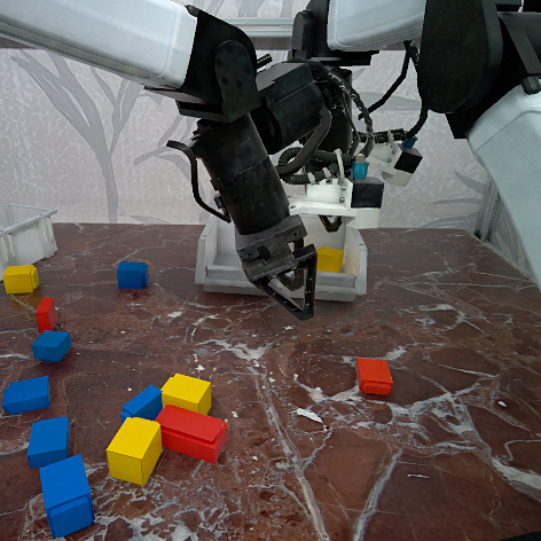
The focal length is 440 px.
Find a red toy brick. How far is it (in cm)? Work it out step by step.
Position in the image: (370, 381)
Endpoints: (356, 375), (390, 375)
Size in pixels = 390 − 356 = 34 px
Physical size ≈ 3.5 cm
Distance from the camera = focal length × physical size ÷ size in pixels = 440 × 3.5 ÷ 34 = 45.3 cm
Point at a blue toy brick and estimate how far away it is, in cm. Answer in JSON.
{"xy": [59, 500], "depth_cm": 31.6}
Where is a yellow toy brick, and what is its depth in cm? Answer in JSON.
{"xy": [21, 276], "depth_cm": 65.5}
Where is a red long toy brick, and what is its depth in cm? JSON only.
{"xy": [204, 437], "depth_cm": 37.8}
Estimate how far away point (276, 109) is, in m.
0.399
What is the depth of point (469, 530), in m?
0.327
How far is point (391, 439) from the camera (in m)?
0.406
